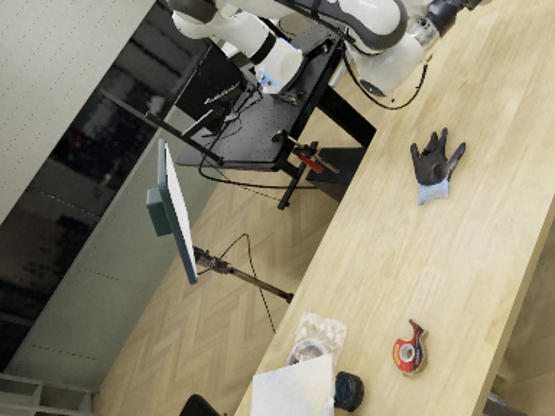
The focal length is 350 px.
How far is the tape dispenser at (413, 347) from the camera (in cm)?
59.0
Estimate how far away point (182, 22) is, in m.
1.023
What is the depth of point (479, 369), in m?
0.518
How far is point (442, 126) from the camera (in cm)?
82.1
